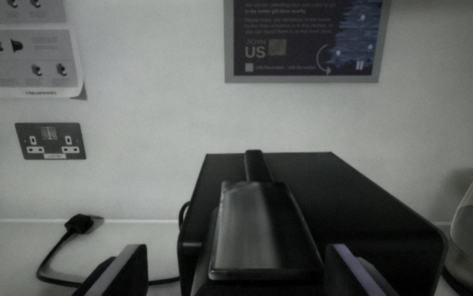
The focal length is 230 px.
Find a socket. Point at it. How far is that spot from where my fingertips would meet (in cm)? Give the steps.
Where the fingertips would meet: pixel (236, 254), depth ≈ 10.1 cm
Socket: pixel (33, 146), depth ≈ 52.4 cm
Forward = object depth − fingertip depth = 52.4 − 10.1 = 42.3 cm
Right of the fingertips ≈ -45.9 cm
Down from the fingertips ≈ -5.0 cm
Straight-line distance = √(forward² + right² + down²) = √(42.3² + (-45.9)² + (-5.0)²) = 62.6 cm
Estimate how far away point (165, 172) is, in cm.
53.9
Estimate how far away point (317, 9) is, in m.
0.44
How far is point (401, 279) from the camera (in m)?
0.16
